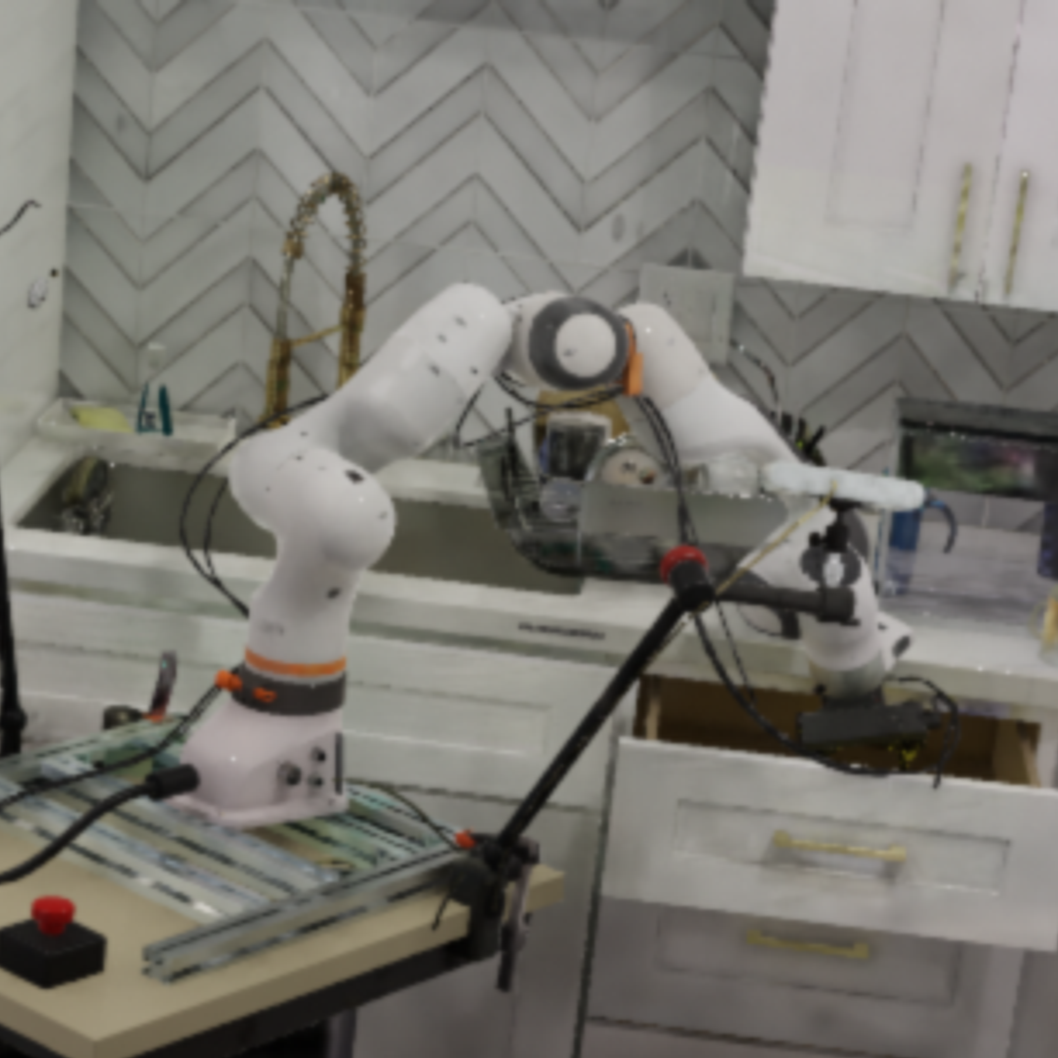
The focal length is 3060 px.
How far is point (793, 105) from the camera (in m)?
3.74
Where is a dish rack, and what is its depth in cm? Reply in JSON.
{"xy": [596, 548], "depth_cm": 389.8}
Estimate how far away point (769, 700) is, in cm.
392.7
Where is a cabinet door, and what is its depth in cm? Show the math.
Pixel: (911, 150)
Edges: (761, 122), (998, 153)
Size in pixels = √((998 − 761)² + (153 − 122)²) = 239 px
True size ≈ 29.2 cm
Depth = focal length × true size / size in pixels = 3060 × 29.2 / 239 = 373.9 cm
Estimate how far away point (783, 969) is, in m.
3.77
